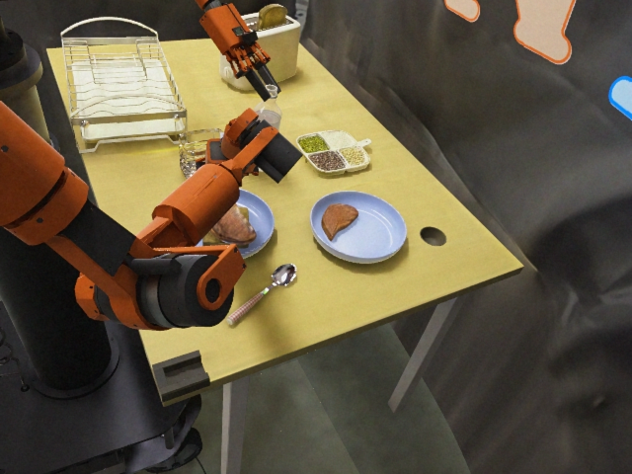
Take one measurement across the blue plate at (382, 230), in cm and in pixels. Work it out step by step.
Physical size ~ 21.2 cm
Edge pixels: (310, 215), (405, 239)
Apparent size = sqrt((405 - 310)**2 + (239 - 215)**2) = 98 px
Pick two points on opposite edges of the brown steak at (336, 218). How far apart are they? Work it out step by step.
Physical size ~ 6.4 cm
Edge pixels: (326, 208), (346, 228)
Apparent size = sqrt((346 - 326)**2 + (228 - 208)**2) = 28 px
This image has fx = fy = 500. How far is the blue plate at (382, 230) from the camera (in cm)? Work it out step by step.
Distance = focal length * physical size / apparent size = 500 * 21.2 / 98 = 108.2 cm
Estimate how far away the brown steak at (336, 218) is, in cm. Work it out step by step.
Distance = focal length * physical size / apparent size = 500 * 6.4 / 28 = 114.3 cm
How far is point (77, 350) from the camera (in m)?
1.000
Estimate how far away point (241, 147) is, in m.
0.672
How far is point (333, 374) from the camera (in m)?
1.674
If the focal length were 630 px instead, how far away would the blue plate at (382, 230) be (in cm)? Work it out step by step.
Distance = focal length * physical size / apparent size = 630 * 21.2 / 98 = 136.3 cm
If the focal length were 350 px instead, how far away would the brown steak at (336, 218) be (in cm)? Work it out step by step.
Distance = focal length * physical size / apparent size = 350 * 6.4 / 28 = 80.0 cm
